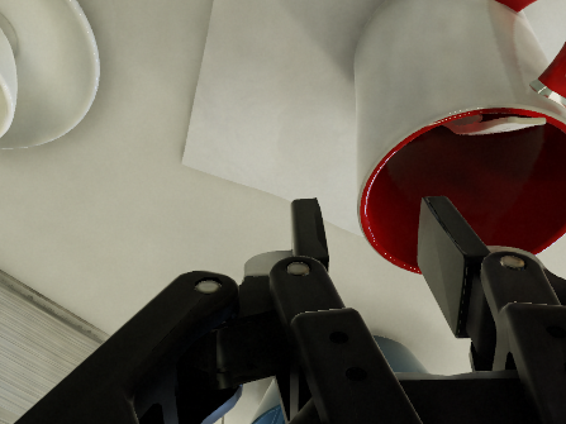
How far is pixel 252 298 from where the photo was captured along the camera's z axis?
124 mm

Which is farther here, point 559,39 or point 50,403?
point 559,39

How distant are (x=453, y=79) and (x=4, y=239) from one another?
0.319 meters

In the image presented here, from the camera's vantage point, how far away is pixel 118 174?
36.5 centimetres

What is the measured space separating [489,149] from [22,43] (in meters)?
0.239

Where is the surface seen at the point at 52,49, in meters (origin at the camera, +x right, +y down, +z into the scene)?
(-0.115, -0.081, 0.297)

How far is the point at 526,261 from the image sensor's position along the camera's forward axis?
126 mm

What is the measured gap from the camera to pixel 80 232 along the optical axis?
399 millimetres

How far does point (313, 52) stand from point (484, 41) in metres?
0.099

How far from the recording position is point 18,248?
0.410 meters

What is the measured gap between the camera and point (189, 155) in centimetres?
35.1

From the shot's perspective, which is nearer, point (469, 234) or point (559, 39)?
point (469, 234)

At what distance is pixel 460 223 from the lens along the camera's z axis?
14.8 centimetres

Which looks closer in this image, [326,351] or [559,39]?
[326,351]

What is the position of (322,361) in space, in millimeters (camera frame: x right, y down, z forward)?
(6, 22, 90)

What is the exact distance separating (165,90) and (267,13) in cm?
7.2

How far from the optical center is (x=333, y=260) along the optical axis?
0.419 metres

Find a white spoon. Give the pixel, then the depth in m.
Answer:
[510, 123], 0.180 m
